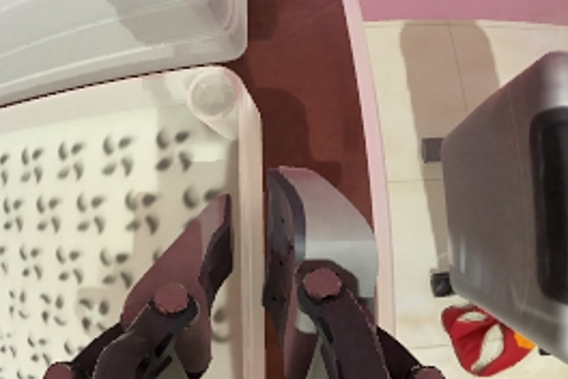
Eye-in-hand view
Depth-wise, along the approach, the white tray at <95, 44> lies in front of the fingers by 8.2 cm.
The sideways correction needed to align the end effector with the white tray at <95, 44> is 7.7 cm to the left.
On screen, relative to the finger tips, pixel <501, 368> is lower.
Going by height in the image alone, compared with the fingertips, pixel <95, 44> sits higher.
